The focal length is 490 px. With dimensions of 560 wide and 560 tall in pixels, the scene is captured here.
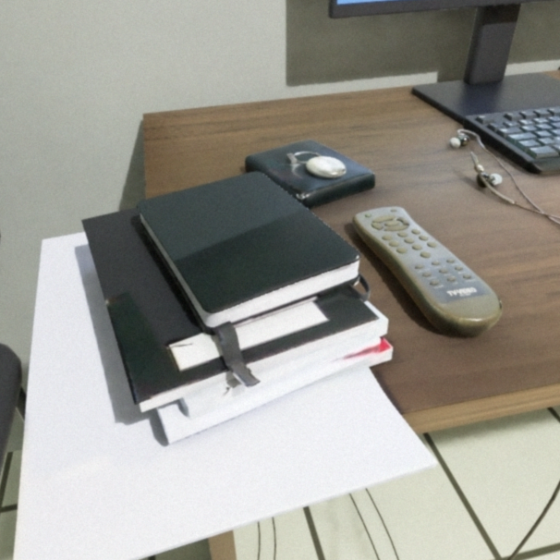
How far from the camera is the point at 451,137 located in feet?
2.065

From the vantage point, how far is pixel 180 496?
0.248 m

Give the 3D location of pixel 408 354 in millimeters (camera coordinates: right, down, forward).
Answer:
(84, 48, 331)

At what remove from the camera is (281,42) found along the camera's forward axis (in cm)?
73.4

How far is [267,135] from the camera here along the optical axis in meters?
0.647

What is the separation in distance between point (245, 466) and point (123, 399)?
86 millimetres

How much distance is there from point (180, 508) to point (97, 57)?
64.8cm

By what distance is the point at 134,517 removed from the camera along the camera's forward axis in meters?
0.239

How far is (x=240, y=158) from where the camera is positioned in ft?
1.929

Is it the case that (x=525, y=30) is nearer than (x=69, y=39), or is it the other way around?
(x=69, y=39)

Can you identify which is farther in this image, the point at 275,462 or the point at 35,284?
the point at 35,284

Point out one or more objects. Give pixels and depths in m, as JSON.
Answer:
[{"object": "black diary", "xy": [231, 230], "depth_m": 0.329}, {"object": "white sheets", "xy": [197, 405], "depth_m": 0.253}, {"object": "olive green remote", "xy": [394, 227], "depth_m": 0.417}, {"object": "black exercise book", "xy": [130, 269], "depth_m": 0.329}]

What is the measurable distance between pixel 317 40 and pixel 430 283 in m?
0.541

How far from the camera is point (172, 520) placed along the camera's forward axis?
0.238 m

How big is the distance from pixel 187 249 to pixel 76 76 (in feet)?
1.713

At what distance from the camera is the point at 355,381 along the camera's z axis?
12.08 inches

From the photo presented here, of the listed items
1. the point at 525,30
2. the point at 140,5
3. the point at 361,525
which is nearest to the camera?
the point at 140,5

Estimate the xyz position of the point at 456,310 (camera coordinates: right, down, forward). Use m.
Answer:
(0.114, 0.020, 0.331)
